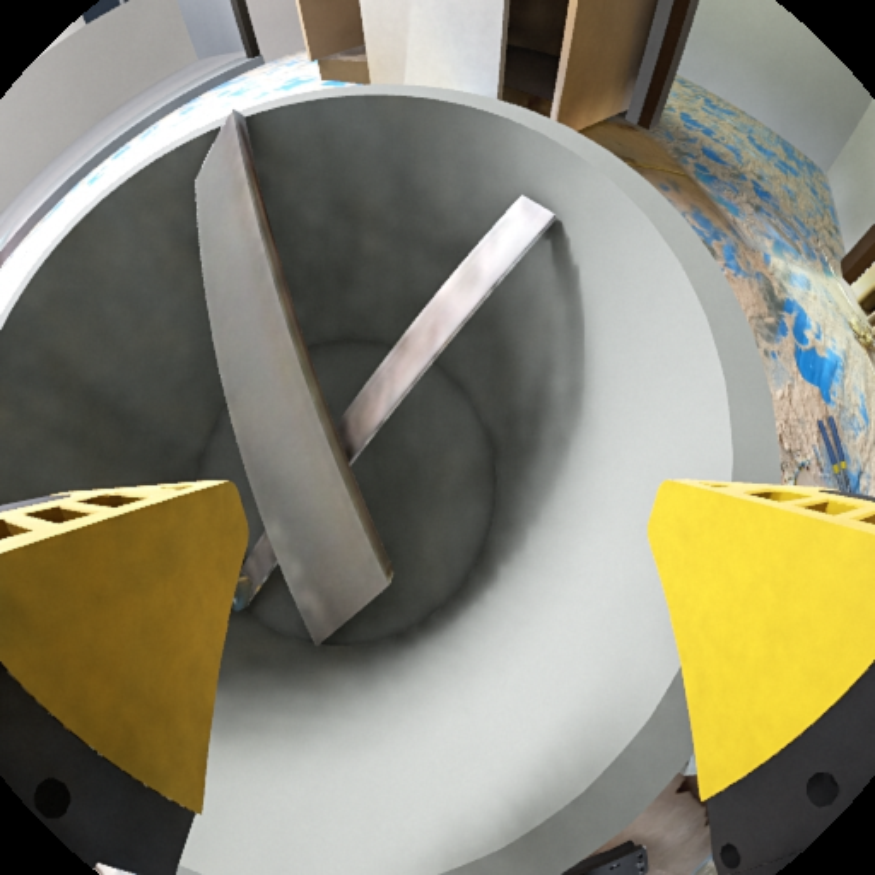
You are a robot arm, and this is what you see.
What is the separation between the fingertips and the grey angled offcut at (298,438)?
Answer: 18.3 centimetres, roughly.
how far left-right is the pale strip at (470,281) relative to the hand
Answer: Roughly 1.6 centimetres to the right.
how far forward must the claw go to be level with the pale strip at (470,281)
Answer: The pale strip at (470,281) is 16.8 centimetres ahead.
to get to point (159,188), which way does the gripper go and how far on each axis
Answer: 22.5 centimetres to the left, 14.1 centimetres up and 20.4 centimetres forward in the gripper frame.
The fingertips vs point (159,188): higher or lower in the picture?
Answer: The fingertips are lower in the picture.
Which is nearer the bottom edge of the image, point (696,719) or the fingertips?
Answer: Point (696,719) is nearer the bottom of the image than the fingertips.
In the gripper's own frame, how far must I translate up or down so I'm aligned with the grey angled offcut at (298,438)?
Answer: The gripper's vertical error to the grey angled offcut at (298,438), expressed in its own frame, is 5.3 centimetres down.
